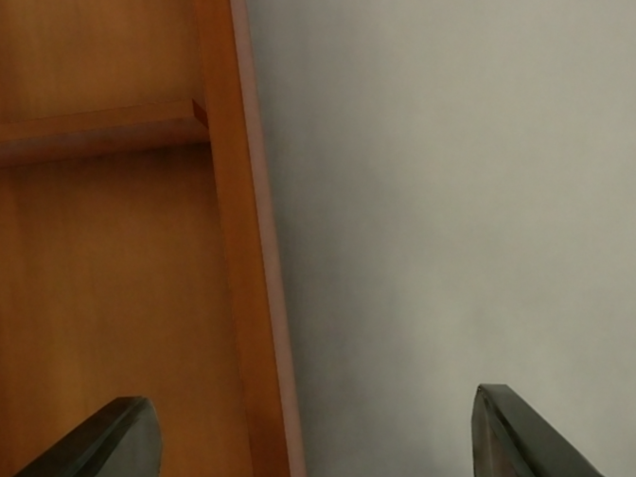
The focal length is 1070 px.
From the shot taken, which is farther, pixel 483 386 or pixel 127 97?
pixel 127 97

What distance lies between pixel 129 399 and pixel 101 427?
14 millimetres

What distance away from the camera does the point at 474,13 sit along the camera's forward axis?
0.239 metres

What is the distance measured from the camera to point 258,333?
181 mm

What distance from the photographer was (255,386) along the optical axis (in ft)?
0.592

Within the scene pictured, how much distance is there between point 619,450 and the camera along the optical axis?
0.239 m

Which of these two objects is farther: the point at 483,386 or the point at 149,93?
the point at 149,93

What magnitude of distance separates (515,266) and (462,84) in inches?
1.68

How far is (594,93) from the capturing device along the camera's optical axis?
0.239 meters

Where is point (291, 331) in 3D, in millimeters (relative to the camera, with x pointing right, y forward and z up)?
(-6, 239, -21)

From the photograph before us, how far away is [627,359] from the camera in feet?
0.783

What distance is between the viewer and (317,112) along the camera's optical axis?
9.41 inches

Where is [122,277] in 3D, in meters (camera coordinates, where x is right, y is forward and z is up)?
(-0.042, 0.228, -0.008)

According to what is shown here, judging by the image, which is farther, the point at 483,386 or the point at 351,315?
the point at 351,315

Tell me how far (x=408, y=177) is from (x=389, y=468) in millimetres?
65

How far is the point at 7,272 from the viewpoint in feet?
0.748

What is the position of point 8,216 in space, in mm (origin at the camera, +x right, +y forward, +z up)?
(-66, 228, 5)

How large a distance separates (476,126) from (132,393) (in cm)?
9.6

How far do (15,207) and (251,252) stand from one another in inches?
2.82

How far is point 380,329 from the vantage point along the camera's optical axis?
239mm
